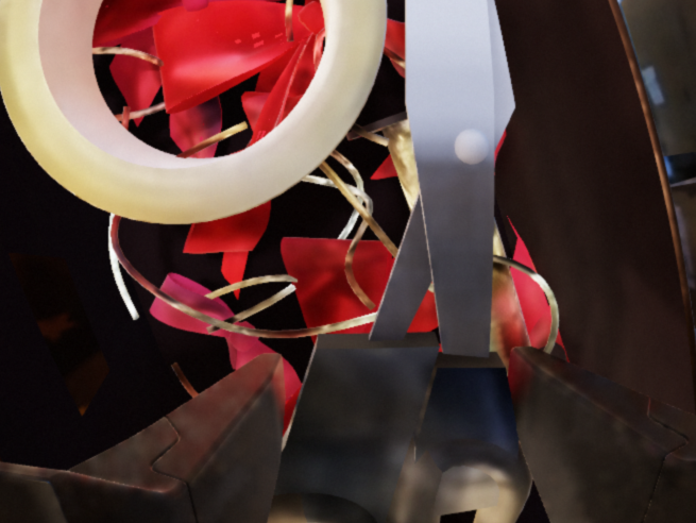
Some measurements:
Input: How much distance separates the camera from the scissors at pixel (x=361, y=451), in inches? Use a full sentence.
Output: The z-distance from the camera to the scissors at pixel (x=361, y=451) is 4.0 in.
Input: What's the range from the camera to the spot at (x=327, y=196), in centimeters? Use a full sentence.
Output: The range from the camera to the spot at (x=327, y=196) is 22.4 cm.
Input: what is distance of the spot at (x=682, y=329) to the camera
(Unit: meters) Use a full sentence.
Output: The z-distance from the camera to the spot at (x=682, y=329) is 0.127 m.
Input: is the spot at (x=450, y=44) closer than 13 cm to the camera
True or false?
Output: True.
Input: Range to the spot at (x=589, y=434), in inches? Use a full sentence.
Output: Looking through the camera, the spot at (x=589, y=434) is about 2.8 in away.
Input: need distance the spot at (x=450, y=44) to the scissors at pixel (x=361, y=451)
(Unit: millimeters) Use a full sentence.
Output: The spot at (x=450, y=44) and the scissors at pixel (x=361, y=451) are 75 mm apart.
